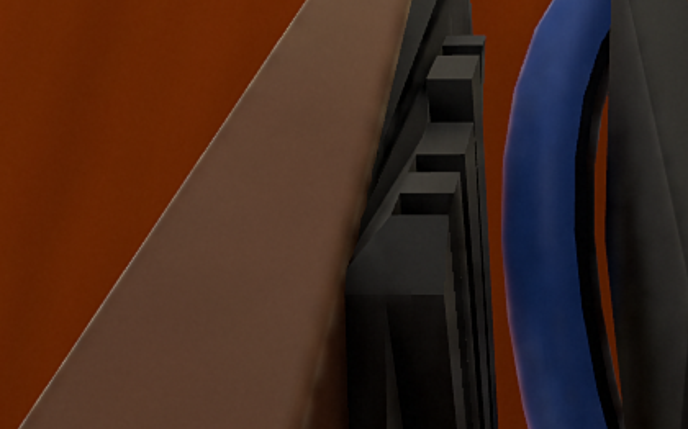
- From the camera, how far is the point at (15, 411)?
- about 3.6 inches
- From the camera, how far is the point at (38, 392)?
- about 3.6 inches
- From the camera, how far is the point at (167, 43)?
- about 3.7 inches
